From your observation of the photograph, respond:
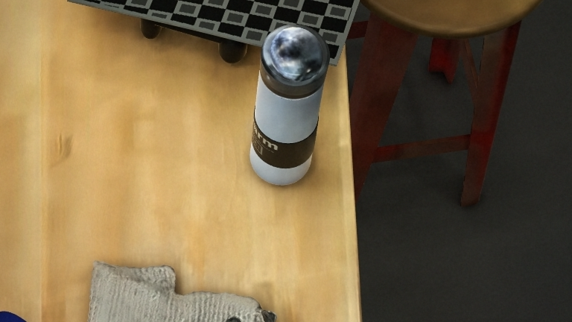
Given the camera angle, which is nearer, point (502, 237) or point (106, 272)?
point (106, 272)

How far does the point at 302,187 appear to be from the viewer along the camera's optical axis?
2672 mm

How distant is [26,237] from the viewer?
2618 millimetres

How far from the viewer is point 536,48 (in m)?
3.909

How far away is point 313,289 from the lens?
2618mm

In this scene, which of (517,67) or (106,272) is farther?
(517,67)

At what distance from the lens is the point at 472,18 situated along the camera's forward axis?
10.287ft

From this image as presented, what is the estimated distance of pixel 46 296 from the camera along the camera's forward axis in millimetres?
2589

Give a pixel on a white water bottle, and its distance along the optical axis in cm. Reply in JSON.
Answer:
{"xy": [293, 142], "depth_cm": 256.4}

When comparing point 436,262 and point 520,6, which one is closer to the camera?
point 520,6

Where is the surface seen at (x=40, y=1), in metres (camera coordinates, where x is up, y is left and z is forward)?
(0.190, 0.292, 2.751)

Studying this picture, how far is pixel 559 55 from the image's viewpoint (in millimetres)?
3907

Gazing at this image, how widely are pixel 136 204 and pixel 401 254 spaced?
3.765 feet

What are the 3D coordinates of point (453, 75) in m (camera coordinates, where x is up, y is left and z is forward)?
(0.141, -0.278, 3.832)

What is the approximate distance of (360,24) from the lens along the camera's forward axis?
364.2cm

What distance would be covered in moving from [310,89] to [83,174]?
0.346 m

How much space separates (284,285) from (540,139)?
1305mm

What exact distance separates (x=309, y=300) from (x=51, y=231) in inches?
11.90
